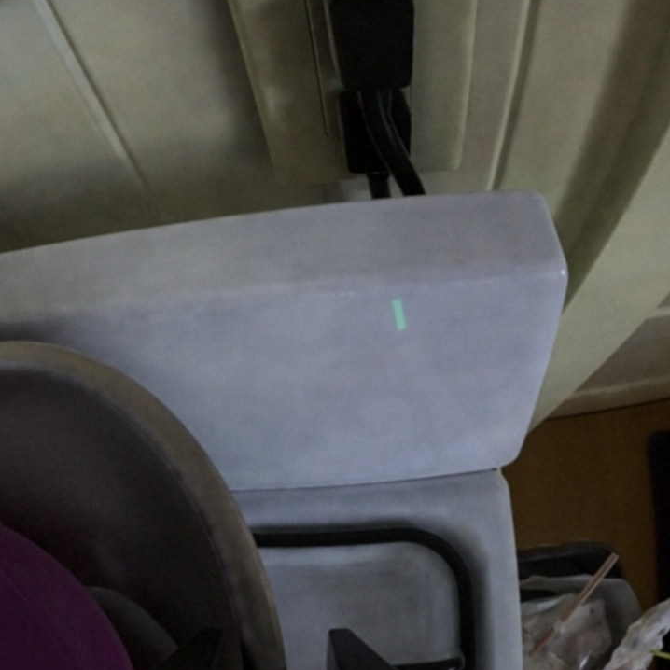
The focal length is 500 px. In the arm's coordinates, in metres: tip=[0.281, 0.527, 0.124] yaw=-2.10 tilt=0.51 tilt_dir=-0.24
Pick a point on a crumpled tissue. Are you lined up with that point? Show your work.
Crumpled tissue: pixel (542, 669)
Going straight down, the gripper lands at: (327, 604)
Offset right in the picture ≈ 0.173 m
Offset up in the picture ≈ -0.099 m
Picture right, in the arm's axes = (cos(yaw), sin(yaw)) = (cos(-2.10), sin(-2.10)) = (-0.505, -0.863)
Picture up, in the arm's axes = (-sin(yaw), cos(yaw)) = (0.863, -0.505)
Move = offset right * picture right + offset up * picture up = 0.173 * (-0.505, -0.863) + (-0.099) * (0.863, -0.505) = (-0.173, -0.099) m
New position = tip + move = (0.281, 0.527) + (-0.173, -0.099) = (0.108, 0.428) m
Distance to move = sqrt((-0.173)^2 + (-0.099)^2) = 0.199 m
Lined up (within 0.02 m)? 0.199 >= 0.02, so no
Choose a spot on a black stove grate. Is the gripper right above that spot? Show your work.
Black stove grate: pixel (422, 669)
Going straight down, the gripper lands at: (327, 604)
Offset right in the picture ≈ 0.038 m
Offset up in the picture ≈ -0.023 m
Picture right, in the arm's axes = (cos(yaw), sin(yaw)) = (cos(-2.10), sin(-2.10)) = (-0.505, -0.863)
Picture up, in the arm's axes = (-sin(yaw), cos(yaw)) = (0.863, -0.505)
Move = offset right * picture right + offset up * picture up = 0.038 * (-0.505, -0.863) + (-0.023) * (0.863, -0.505) = (-0.039, -0.021) m
New position = tip + move = (0.281, 0.527) + (-0.039, -0.021) = (0.242, 0.506) m
Distance to move = sqrt((-0.039)^2 + (-0.021)^2) = 0.044 m
Lined up (within 0.02 m)? 0.044 >= 0.02, so no
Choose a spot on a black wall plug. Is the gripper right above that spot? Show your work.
Black wall plug: pixel (383, 59)
Going straight down, the gripper lands at: (327, 604)
Offset right in the picture ≈ 0.036 m
Offset up in the picture ≈ 0.145 m
Picture right, in the arm's axes = (cos(yaw), sin(yaw)) = (cos(-2.10), sin(-2.10)) = (-0.505, -0.863)
Picture up, in the arm's axes = (-sin(yaw), cos(yaw)) = (0.863, -0.505)
Move = offset right * picture right + offset up * picture up = 0.036 * (-0.505, -0.863) + 0.145 * (0.863, -0.505) = (0.107, -0.104) m
New position = tip + move = (0.281, 0.527) + (0.107, -0.104) = (0.388, 0.423) m
Distance to move = sqrt(0.107^2 + (-0.104)^2) = 0.149 m
Lined up (within 0.02 m)? 0.149 >= 0.02, so no
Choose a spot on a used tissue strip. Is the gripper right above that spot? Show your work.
Used tissue strip: pixel (631, 653)
Going straight down, the gripper lands at: (327, 604)
Offset right in the picture ≈ 0.248 m
Offset up in the picture ≈ -0.098 m
Picture right, in the arm's axes = (cos(yaw), sin(yaw)) = (cos(-2.10), sin(-2.10)) = (-0.505, -0.863)
Picture up, in the arm's axes = (-sin(yaw), cos(yaw)) = (0.863, -0.505)
Move = offset right * picture right + offset up * picture up = 0.248 * (-0.505, -0.863) + (-0.098) * (0.863, -0.505) = (-0.210, -0.165) m
New position = tip + move = (0.281, 0.527) + (-0.210, -0.165) = (0.071, 0.362) m
Distance to move = sqrt((-0.210)^2 + (-0.165)^2) = 0.267 m
Lined up (within 0.02 m)? 0.267 >= 0.02, so no
